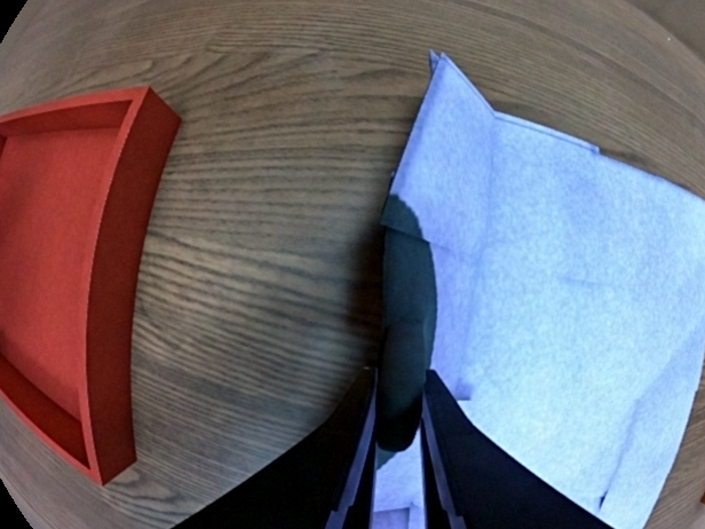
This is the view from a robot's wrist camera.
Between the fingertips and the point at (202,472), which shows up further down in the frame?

the point at (202,472)

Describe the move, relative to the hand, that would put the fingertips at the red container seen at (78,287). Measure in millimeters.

left by 202, up by 9, forward by 36

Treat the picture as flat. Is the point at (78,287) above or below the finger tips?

above

